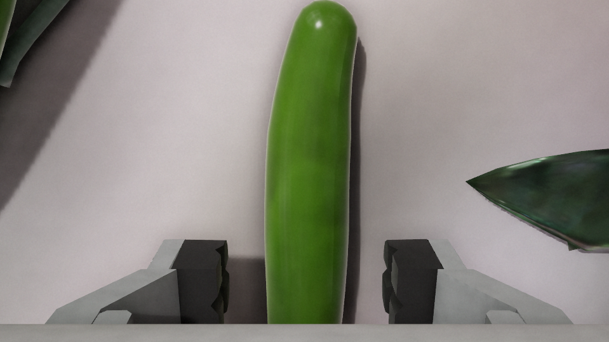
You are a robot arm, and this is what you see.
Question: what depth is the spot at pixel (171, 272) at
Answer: 104 mm

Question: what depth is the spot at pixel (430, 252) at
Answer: 114 mm

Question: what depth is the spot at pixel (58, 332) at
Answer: 71 mm

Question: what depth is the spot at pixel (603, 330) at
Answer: 72 mm

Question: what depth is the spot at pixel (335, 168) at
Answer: 120 mm

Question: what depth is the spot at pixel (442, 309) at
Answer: 107 mm

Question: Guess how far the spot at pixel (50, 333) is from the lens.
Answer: 71 mm

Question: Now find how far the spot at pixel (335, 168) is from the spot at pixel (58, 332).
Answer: 68 mm

